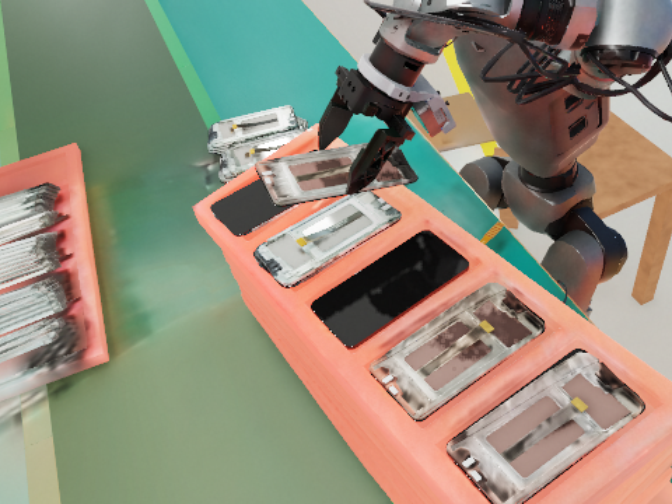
> is the point at (x=429, y=361) further away than 10in from cam
yep
> How far off is the silver framed screen assembly seen at (x=303, y=172) from whoever took this picture?
27.0in
> I want to know how far the point at (x=60, y=186) is from the camera.
48.3in
> Which is at a greater distance from the camera, the point at (x=591, y=76) or the point at (x=539, y=4)?
the point at (x=591, y=76)
> Which has more distance from the camera: the point at (x=550, y=105) or the point at (x=525, y=209)?
the point at (x=525, y=209)
> Camera-to-point at (x=455, y=147) range?
91.3in
> I need the actual distance from the silver framed screen assembly seen at (x=303, y=172) to the point at (x=60, y=186), not the on-screen one.
28.1in
